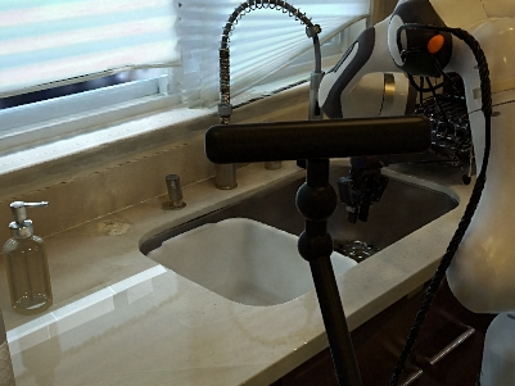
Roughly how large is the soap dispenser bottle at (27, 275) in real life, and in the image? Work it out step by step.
Actual span: about 13.2 cm
Edges: (22, 238), (33, 314)
Span in pixels = sqrt((33 - 22)^2 + (314 - 238)^2) = 77 px
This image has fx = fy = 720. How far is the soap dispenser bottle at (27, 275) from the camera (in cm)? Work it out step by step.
Distance from the camera = focal length * actual span / span in pixels = 720 * 13.2 / 77 = 123.4 cm
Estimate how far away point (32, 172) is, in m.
1.406
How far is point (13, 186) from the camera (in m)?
1.385
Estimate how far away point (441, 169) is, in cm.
177.9
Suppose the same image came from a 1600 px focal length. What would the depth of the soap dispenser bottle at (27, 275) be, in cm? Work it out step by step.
Distance from the camera = focal length * actual span / span in pixels = 1600 * 13.2 / 77 = 274.3 cm
